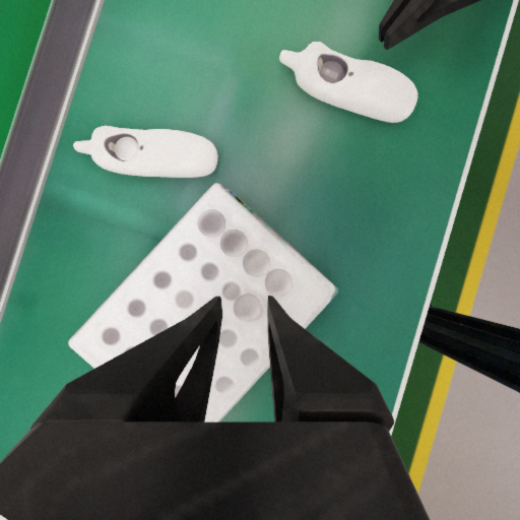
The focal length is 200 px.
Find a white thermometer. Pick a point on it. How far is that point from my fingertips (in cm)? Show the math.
Where the fingertips would meet: at (244, 304), depth ≈ 12.0 cm
White thermometer: at (359, 89), depth ≈ 16.0 cm
Ahead = object depth − fingertip depth = 16.0 − 12.0 = 4.0 cm
Right of the fingertips ≈ 8.7 cm
Down from the fingertips ≈ -16.0 cm
Straight-line distance = √(ahead² + right² + down²) = √(4.0² + 8.7² + (-16.0)²) = 18.6 cm
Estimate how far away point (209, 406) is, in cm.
14.8
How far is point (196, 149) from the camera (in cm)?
16.0
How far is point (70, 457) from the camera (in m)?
0.04
